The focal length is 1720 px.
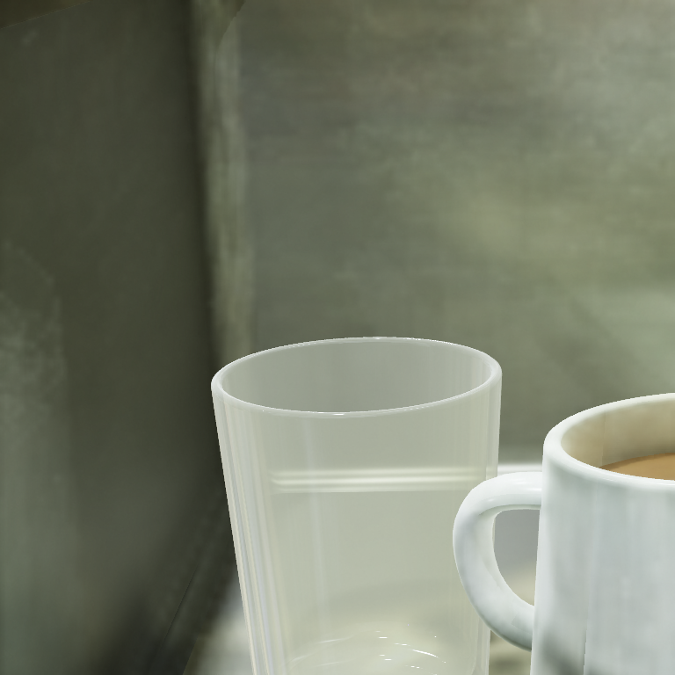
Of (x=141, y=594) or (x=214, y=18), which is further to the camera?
(x=214, y=18)

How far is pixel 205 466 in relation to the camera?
641 mm

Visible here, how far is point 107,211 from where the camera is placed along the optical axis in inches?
19.69

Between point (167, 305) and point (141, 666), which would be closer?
point (141, 666)

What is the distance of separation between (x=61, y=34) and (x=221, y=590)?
21.0 cm

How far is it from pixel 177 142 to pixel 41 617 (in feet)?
0.766

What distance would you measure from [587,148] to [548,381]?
0.297 ft

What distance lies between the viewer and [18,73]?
413 millimetres

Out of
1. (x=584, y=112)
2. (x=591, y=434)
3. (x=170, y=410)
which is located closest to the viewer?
(x=591, y=434)

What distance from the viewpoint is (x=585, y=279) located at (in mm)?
650

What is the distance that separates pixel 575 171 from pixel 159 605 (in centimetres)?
22.6

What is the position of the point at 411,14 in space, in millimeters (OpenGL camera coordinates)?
(27, 118, -631)

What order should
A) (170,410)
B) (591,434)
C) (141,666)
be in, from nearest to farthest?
(591,434)
(141,666)
(170,410)

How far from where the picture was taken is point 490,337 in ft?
2.163

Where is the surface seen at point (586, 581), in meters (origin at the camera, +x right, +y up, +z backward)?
(0.058, -0.057, -0.402)

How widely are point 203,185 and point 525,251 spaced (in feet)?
0.405

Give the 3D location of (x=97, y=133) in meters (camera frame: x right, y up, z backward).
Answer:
(-0.068, 0.058, -0.490)

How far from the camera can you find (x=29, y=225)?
1.375 ft

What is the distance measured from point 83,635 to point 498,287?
25.4 cm

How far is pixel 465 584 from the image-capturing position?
0.444m

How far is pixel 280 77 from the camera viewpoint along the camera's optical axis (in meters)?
0.641

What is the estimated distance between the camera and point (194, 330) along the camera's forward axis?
628mm

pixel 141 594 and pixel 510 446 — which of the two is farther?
pixel 510 446
